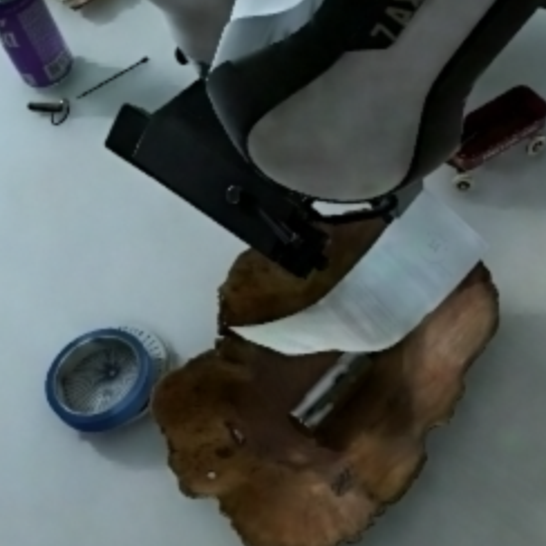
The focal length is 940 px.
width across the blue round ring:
3.8 in
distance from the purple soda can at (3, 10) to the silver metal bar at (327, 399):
22.8 in
